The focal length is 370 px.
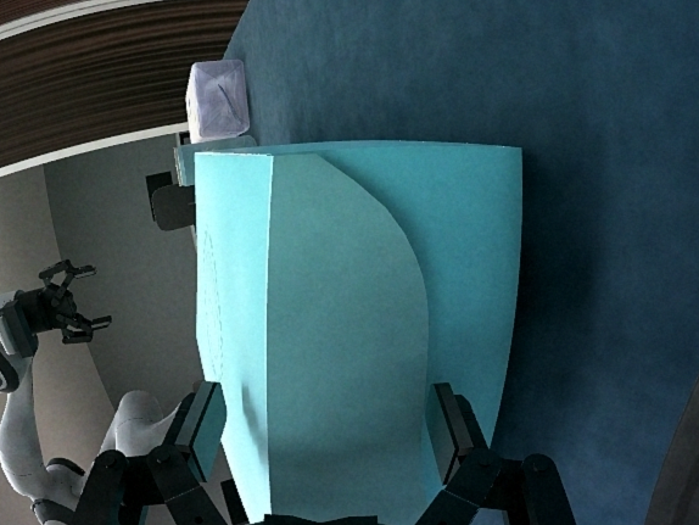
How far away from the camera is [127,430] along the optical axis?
22.55 inches

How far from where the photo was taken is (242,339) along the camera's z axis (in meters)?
0.128

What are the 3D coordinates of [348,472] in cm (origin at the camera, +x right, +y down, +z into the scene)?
(0.0, 8.0, 12.4)

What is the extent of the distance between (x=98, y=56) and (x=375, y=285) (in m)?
1.105

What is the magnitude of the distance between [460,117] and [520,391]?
0.134 metres

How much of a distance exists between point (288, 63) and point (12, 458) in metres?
0.873

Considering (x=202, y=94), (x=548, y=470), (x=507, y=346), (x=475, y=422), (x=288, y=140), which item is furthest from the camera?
(x=202, y=94)

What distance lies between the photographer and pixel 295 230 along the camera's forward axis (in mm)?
91

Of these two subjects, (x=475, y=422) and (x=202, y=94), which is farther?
(x=202, y=94)

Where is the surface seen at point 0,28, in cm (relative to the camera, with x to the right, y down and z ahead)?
(-84.2, -56.8, 45.8)

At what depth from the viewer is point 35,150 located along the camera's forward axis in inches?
35.69

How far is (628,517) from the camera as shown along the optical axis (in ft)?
0.329

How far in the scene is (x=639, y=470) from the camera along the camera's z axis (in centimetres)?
9.8

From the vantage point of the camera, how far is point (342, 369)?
0.110m

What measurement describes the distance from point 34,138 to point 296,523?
138.8 centimetres

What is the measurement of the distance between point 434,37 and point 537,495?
192 millimetres

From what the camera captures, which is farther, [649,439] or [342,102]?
[342,102]

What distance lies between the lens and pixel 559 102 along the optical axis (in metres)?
0.109

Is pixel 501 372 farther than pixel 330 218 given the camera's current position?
Yes

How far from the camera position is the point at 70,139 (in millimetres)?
959

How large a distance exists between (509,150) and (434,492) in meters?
0.181

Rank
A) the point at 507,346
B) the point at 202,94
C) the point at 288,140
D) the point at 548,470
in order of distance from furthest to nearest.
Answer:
the point at 202,94
the point at 288,140
the point at 507,346
the point at 548,470

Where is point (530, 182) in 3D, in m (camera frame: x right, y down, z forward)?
(0.072, -0.032, 0.132)
